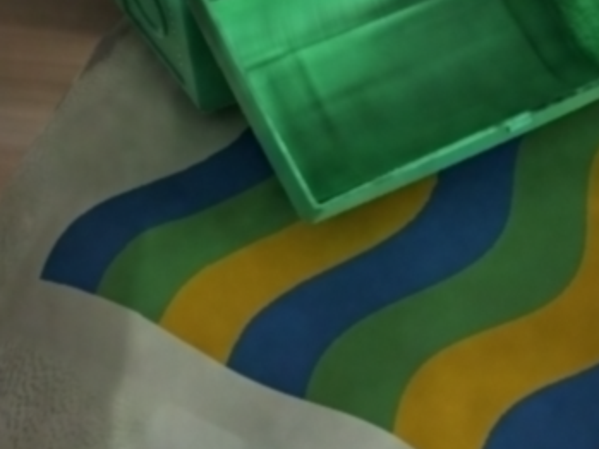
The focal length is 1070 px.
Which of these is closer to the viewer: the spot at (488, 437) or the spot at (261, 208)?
spot at (488, 437)

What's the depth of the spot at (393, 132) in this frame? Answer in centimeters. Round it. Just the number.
33

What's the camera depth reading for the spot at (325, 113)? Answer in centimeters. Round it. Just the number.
33

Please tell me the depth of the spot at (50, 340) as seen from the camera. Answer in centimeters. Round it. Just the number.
29

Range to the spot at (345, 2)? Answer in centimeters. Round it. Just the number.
34

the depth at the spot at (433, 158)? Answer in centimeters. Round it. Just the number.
30

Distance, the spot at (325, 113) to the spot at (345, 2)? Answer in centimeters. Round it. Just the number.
4

